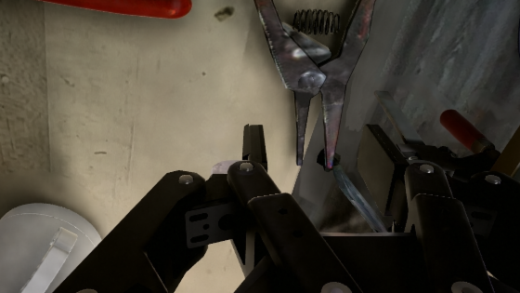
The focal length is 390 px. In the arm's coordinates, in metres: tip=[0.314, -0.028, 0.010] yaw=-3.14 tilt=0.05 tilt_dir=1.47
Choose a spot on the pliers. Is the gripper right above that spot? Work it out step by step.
Pliers: at (296, 64)
Spot straight below the gripper: (302, 114)
Offset right in the picture ≈ -0.005 m
Offset up in the picture ≈ 0.025 m
Picture right, in the arm's axes = (cos(yaw), sin(yaw)) = (cos(-3.14), sin(-3.14)) = (-1.000, -0.002)
Picture up, in the arm's axes = (-sin(yaw), cos(yaw)) = (0.002, -1.000)
Move = offset right × picture right + offset up × picture up = -0.005 × (-1.000, -0.002) + 0.025 × (0.002, -1.000) = (0.005, -0.025) m
New position = tip + move = (0.314, -0.028) + (0.005, -0.025) = (0.319, -0.053) m
Distance to move = √(0.005² + (-0.025)²) = 0.025 m
Lined up (within 0.02 m)? 0.025 ≥ 0.02, so no
